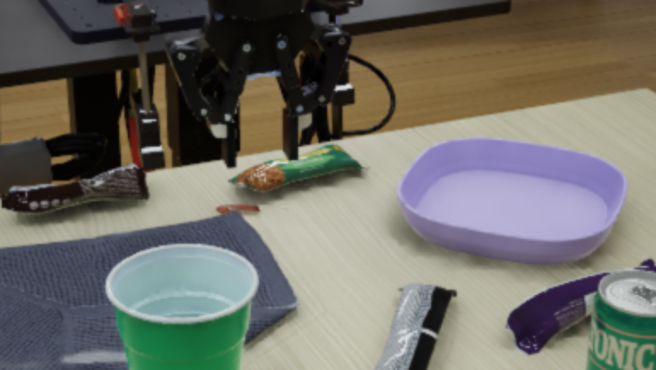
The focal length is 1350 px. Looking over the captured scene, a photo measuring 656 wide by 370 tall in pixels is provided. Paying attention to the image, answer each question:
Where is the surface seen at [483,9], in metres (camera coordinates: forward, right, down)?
(1.383, 0.158, -0.179)

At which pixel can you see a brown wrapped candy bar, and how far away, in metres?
(125, 176), 1.151 metres

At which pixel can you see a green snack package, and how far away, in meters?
[317, 162], 1.188 meters

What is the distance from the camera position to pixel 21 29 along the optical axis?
129.4cm

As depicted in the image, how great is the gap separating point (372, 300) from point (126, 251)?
20.4 cm

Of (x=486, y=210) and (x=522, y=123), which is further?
(x=522, y=123)

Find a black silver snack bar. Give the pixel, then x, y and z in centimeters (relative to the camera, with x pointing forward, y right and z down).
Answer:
(404, 350), at (92.4, 5.2, 11.3)

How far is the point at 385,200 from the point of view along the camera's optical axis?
1.18 m

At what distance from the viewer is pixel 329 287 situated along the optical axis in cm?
104.0

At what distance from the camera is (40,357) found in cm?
93.5

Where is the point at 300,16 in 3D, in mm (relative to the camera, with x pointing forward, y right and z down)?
(988, -20, -124)

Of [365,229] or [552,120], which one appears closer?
[365,229]

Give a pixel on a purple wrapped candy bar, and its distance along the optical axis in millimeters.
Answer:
(540, 317), 967 millimeters

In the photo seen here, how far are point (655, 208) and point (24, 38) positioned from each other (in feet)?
1.97

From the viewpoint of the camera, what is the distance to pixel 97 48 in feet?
4.11

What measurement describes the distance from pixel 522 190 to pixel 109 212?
360 millimetres

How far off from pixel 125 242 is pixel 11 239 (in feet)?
0.32

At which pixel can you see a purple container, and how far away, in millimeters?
[549,219], 1140 millimeters

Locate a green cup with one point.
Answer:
[178, 309]

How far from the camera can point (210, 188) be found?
1192 millimetres

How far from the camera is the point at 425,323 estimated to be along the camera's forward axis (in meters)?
0.96

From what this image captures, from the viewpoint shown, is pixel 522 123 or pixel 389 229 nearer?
pixel 389 229

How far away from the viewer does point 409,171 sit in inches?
45.71
